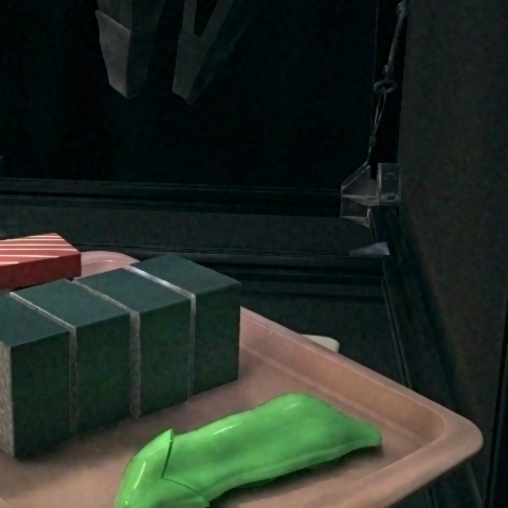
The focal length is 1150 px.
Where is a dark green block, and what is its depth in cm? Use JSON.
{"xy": [20, 348], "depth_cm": 33.2}
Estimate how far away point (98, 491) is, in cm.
32.7
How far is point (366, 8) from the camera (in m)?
0.937
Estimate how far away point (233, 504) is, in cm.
32.1
